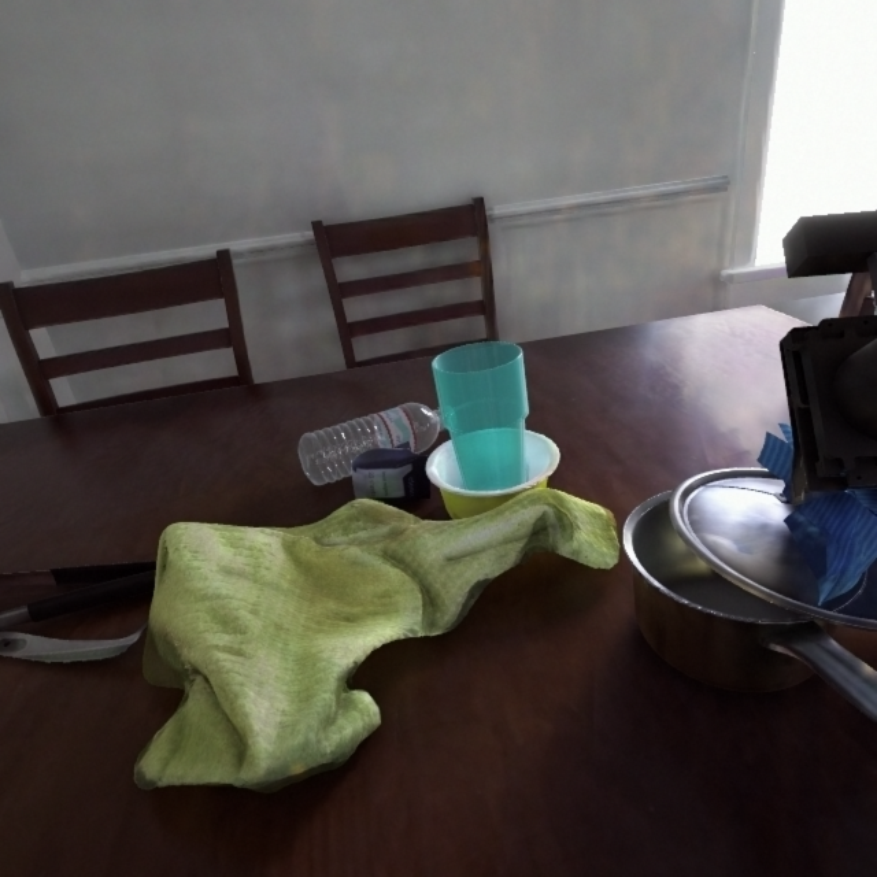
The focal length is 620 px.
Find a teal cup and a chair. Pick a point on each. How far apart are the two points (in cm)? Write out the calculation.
Teal cup: pixel (474, 388), depth ≈ 55.3 cm
Chair: pixel (420, 221), depth ≈ 150.0 cm
Difference in the image plane ≈ 48.8 cm
Depth difference = 150.0 - 55.3 = 94.7 cm
Total distance = sqrt(difference in the image plane^2 + depth difference^2) = sqrt(48.8^2 + 94.7^2) = 106.5 cm
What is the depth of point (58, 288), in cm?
116.9
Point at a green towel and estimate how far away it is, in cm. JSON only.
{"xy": [276, 722], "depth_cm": 36.8}
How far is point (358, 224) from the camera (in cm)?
147.5
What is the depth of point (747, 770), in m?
0.373
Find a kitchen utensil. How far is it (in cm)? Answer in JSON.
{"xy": [66, 651], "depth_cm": 51.6}
